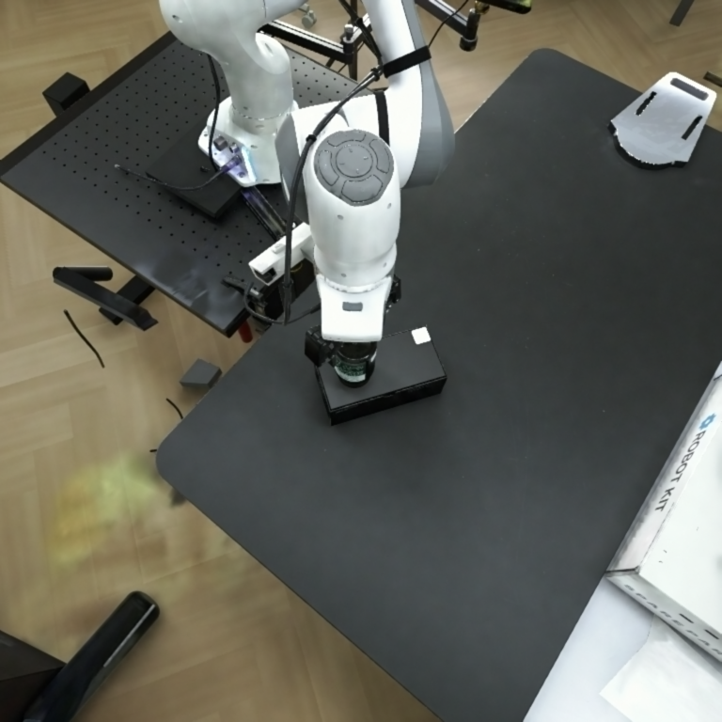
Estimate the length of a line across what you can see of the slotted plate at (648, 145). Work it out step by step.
True size ≈ 16.3 cm
Edges: (628, 106), (697, 139)
Size in pixels = √((697 - 628)² + (139 - 106)²) = 76 px
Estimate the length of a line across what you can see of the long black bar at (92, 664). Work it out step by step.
True size ≈ 9.8 cm
Edges: (77, 651), (107, 677)
Size in pixels = √((107 - 77)² + (677 - 651)²) = 40 px
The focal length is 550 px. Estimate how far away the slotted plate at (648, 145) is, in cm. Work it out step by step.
Distance from the camera = focal length · true size / size in pixels = 550 · 16.3 / 76 = 118.0 cm
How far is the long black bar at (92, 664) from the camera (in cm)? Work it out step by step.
Distance from the camera = focal length · true size / size in pixels = 550 · 9.8 / 40 = 134.8 cm
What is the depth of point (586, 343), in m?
1.009
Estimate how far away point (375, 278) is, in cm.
56.4
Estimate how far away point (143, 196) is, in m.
1.117
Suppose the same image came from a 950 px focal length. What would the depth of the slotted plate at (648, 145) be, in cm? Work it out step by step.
Distance from the camera = focal length · true size / size in pixels = 950 · 16.3 / 76 = 203.8 cm
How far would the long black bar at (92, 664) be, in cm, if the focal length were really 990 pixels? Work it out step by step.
Distance from the camera = focal length · true size / size in pixels = 990 · 9.8 / 40 = 242.6 cm
